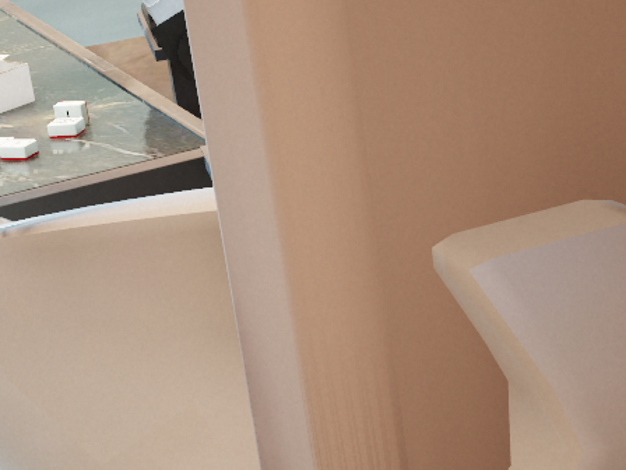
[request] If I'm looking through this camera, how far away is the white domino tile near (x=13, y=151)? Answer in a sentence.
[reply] The white domino tile near (x=13, y=151) lies at roughly 2.14 m from the camera.
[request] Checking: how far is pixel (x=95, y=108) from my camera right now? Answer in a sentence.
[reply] Pixel (x=95, y=108) sits 2.28 m from the camera.
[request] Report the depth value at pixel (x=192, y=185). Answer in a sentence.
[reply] From the viewpoint of this photo, pixel (x=192, y=185) is 2.06 m away.
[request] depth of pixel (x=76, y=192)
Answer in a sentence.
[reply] Pixel (x=76, y=192) sits 2.03 m from the camera.
